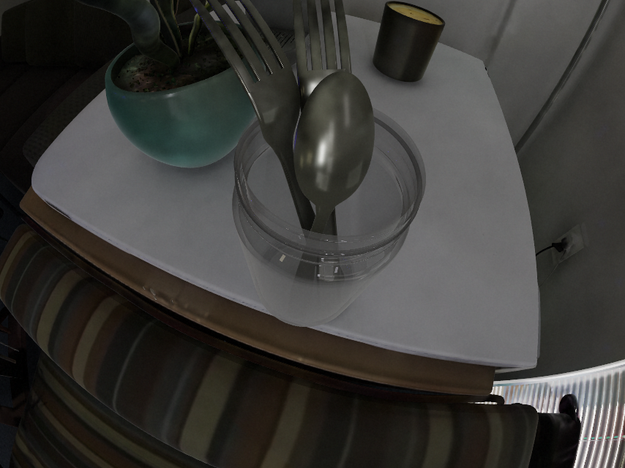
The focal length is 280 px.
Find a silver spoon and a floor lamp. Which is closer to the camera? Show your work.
Silver spoon: pixel (337, 154), depth ≈ 10.6 cm
Floor lamp: pixel (519, 145), depth ≈ 49.3 cm
Compare the depths: 10.6 < 49.3
Answer: silver spoon
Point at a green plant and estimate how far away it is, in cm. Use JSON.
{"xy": [183, 84], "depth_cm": 17.9}
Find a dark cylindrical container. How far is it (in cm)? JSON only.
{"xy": [410, 53], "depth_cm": 33.3}
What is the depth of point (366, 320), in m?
0.20
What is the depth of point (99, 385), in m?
0.17
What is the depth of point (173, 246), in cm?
20.8
